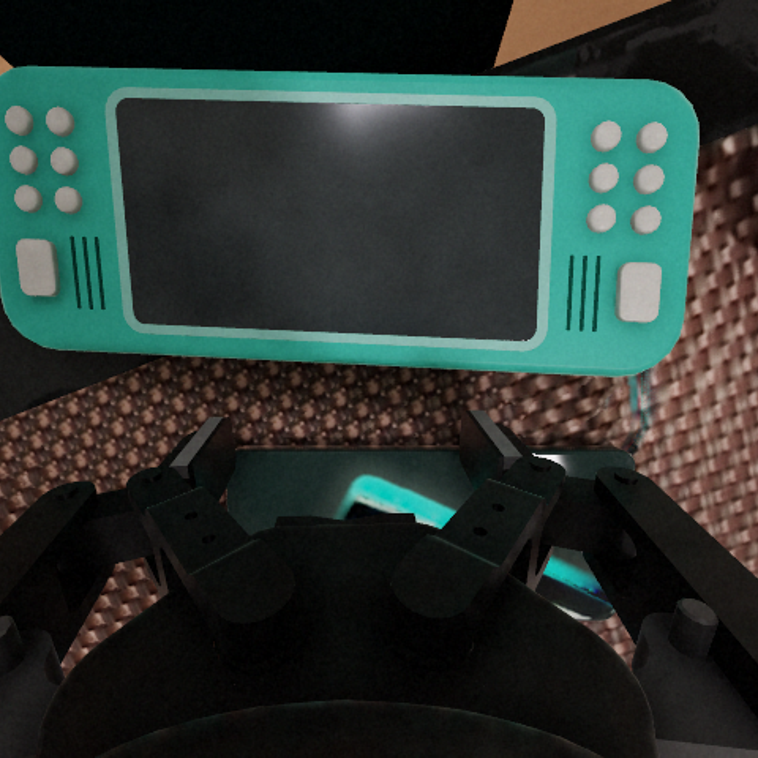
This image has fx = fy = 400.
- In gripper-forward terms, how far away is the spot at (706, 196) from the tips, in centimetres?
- 1.6 cm
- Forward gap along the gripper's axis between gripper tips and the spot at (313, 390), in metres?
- 0.010 m
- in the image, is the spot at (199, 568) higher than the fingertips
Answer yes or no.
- No
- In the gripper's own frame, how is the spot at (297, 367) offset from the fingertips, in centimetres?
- Left 2.0 cm, up 2.2 cm and forward 1.1 cm
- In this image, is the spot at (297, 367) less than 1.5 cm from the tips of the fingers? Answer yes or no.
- No
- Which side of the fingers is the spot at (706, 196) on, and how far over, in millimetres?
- Right 131 mm
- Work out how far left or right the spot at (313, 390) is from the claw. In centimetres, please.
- Left 1.4 cm
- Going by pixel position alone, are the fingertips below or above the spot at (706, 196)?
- Below
